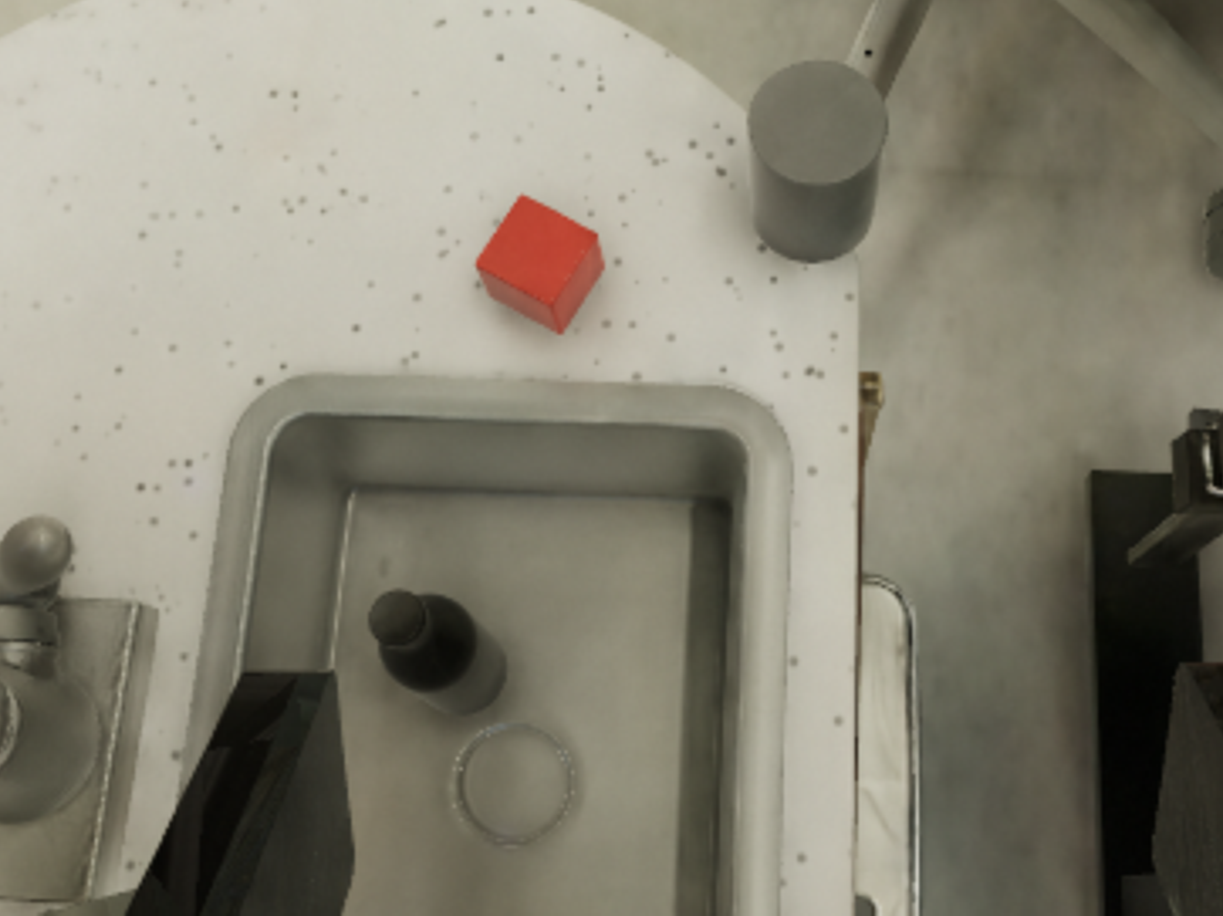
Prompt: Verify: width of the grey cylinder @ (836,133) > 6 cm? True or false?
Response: False

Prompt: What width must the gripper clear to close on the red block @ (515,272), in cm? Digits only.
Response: 3.9

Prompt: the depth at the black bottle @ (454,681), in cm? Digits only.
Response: 49.2

